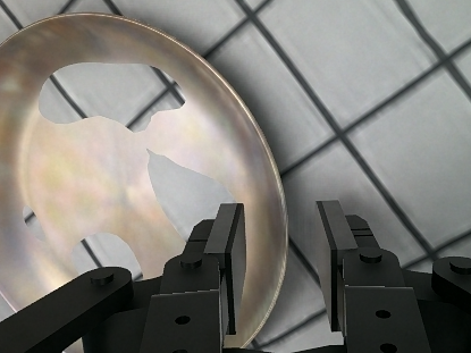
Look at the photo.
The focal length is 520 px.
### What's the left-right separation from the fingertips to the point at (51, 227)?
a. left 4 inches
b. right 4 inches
a

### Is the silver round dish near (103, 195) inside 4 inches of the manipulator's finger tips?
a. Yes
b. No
a

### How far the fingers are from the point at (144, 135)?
3 inches

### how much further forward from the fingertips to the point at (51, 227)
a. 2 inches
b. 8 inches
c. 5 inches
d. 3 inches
a

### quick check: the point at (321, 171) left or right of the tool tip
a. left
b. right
b

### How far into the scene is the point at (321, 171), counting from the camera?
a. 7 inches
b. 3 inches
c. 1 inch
a

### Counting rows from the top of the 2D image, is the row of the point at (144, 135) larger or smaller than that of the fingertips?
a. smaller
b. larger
a

